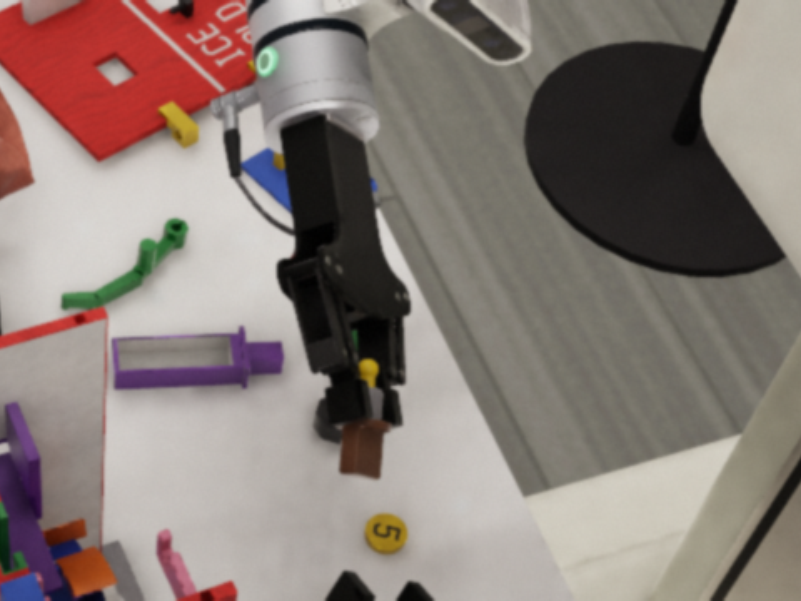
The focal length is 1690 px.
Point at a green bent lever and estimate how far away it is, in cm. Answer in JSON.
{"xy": [156, 254], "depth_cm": 103.7}
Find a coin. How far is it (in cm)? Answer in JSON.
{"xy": [391, 541], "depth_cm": 93.8}
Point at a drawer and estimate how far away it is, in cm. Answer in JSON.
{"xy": [207, 364], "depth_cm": 99.9}
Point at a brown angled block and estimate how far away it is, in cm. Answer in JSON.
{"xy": [357, 448], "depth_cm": 77.2}
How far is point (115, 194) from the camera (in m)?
1.076
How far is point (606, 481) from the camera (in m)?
1.507
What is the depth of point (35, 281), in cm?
102.6
